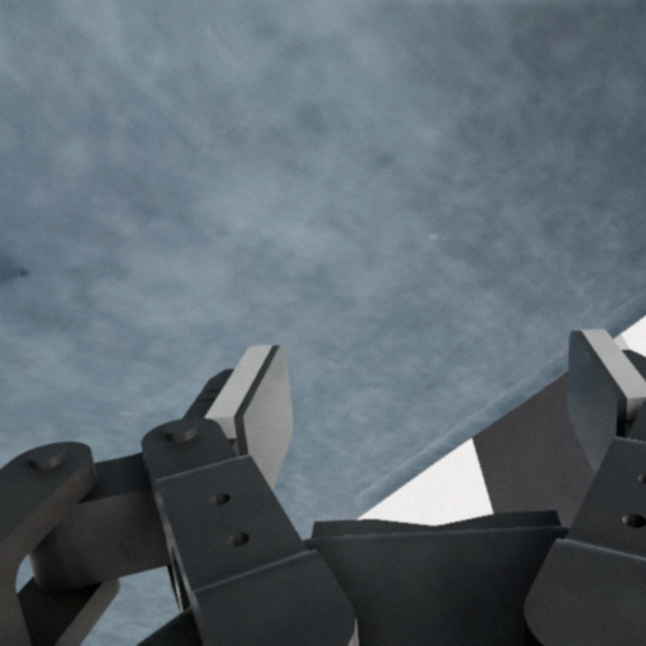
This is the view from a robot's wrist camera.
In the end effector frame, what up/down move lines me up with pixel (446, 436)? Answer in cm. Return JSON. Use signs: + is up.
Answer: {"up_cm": -12.9}
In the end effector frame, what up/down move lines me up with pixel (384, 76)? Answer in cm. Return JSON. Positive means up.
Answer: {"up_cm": 6.3}
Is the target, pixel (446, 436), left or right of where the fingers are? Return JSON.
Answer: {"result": "right"}
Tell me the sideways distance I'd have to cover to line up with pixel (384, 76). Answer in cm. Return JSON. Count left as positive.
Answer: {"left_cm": 1.4}
